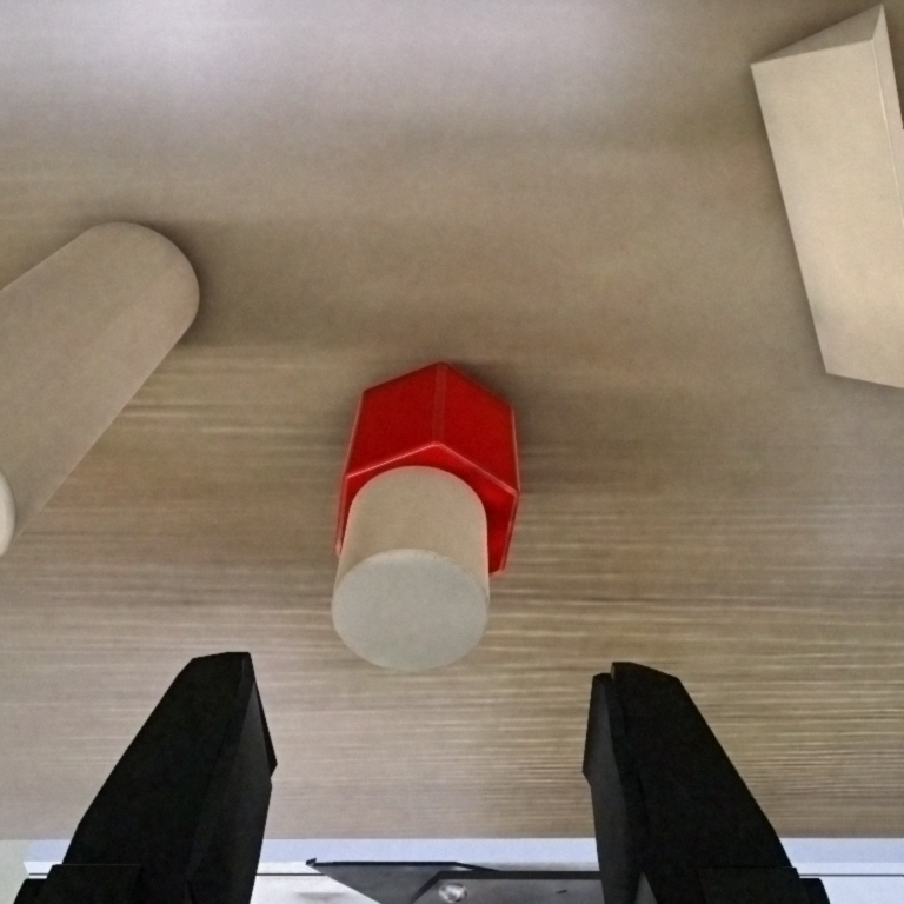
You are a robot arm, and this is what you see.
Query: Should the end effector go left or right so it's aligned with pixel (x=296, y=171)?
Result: From what I can see, left.
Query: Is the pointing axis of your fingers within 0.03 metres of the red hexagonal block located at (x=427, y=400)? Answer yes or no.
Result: yes
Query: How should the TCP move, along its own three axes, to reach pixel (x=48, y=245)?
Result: Estimate: 0.088 metres left, 0.046 metres up and 0.091 metres forward.
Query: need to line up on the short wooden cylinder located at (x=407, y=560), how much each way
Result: 0.004 metres left and 0.011 metres up should do it.
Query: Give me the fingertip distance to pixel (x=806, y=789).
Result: Close to 0.206 metres.
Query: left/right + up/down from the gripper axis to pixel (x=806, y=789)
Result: In the tool frame, pointing the fingers straight at pixel (x=806, y=789) calls for a shift of 0.123 metres right and 0.139 metres down.
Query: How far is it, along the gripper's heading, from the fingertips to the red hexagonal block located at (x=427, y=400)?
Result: Estimated 0.070 metres.
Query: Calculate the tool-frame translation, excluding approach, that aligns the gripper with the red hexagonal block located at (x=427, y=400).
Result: To line the gripper up with the red hexagonal block located at (x=427, y=400) in its own frame, it should move 0.002 metres left and 0.018 metres up.
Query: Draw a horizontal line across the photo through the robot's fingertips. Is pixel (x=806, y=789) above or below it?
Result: In the photo, pixel (x=806, y=789) is below the robot's fingertips.
